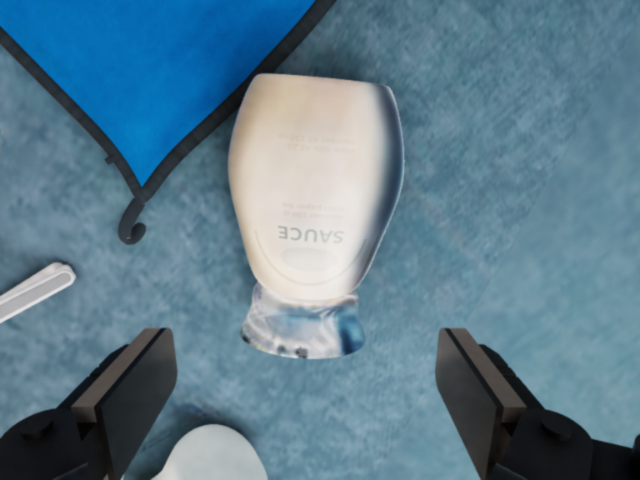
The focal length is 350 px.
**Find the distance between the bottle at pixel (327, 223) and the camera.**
Estimated at 17.7 cm.

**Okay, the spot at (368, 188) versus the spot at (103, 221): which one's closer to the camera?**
The spot at (368, 188) is in front.

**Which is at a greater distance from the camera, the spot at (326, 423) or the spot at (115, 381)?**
The spot at (326, 423) is deeper.

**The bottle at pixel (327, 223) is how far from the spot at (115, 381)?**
About 11.4 cm.

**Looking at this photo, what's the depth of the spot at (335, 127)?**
16.4 cm, roughly.

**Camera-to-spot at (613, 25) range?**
The spot at (613, 25) sits about 18.8 cm away.

